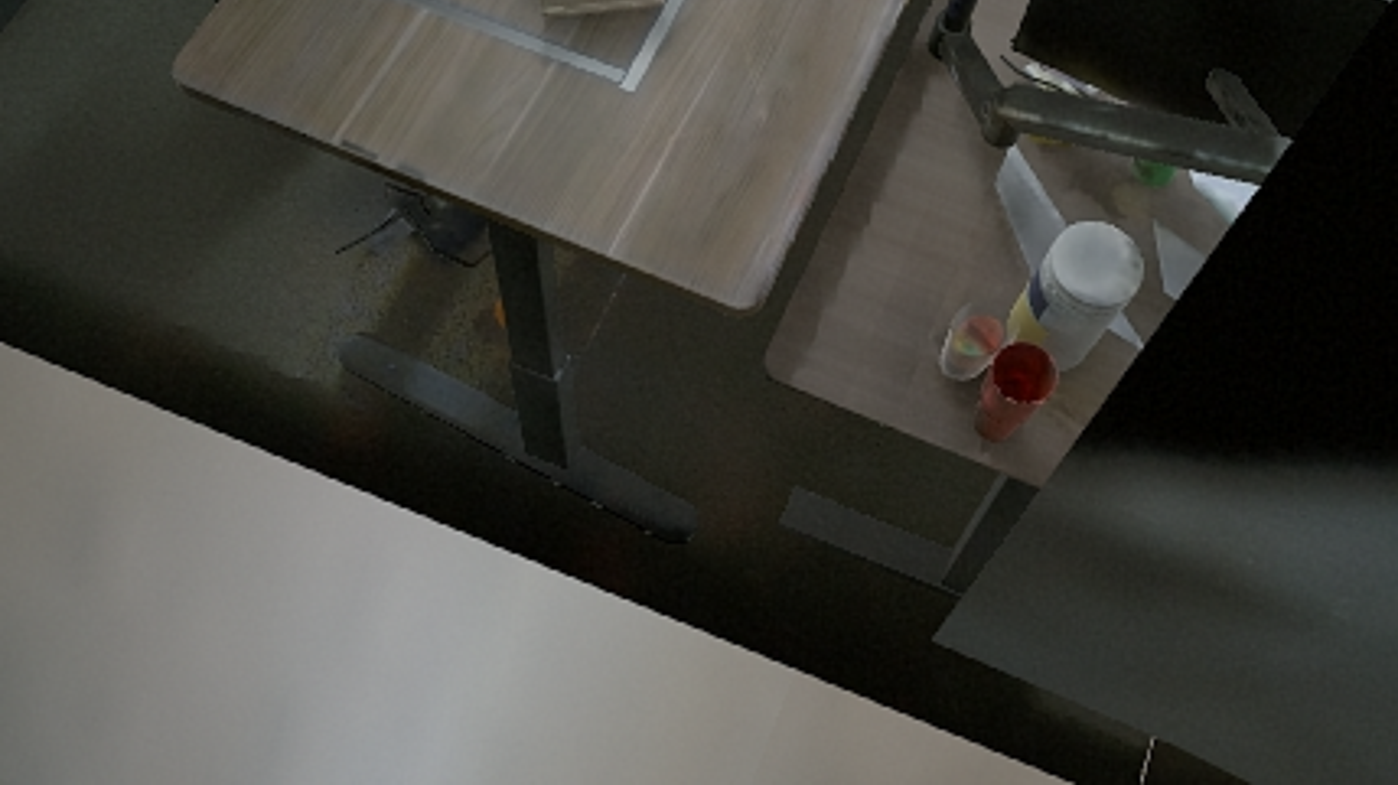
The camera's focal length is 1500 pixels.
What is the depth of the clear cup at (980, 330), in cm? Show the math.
Actual size ~ 11.2 cm
Edges: (942, 369), (1008, 303)
Apparent size = sqrt((1008 - 942)**2 + (369 - 303)**2) = 93 px
Depth = focal length * actual size / apparent size = 1500 * 11.2 / 93 = 180.6 cm
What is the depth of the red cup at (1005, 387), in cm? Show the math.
Actual size ~ 7.0 cm
Edges: (987, 372), (1035, 412)
Apparent size = sqrt((1035 - 987)**2 + (412 - 372)**2) = 62 px
Depth = focal length * actual size / apparent size = 1500 * 7.0 / 62 = 169.4 cm
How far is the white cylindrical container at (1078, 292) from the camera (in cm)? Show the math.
Actual size ~ 10.2 cm
Edges: (1039, 266), (1115, 318)
Apparent size = sqrt((1115 - 1039)**2 + (318 - 266)**2) = 92 px
Depth = focal length * actual size / apparent size = 1500 * 10.2 / 92 = 166.3 cm
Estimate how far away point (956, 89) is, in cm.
198.8
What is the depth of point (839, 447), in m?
2.580
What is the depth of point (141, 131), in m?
2.696
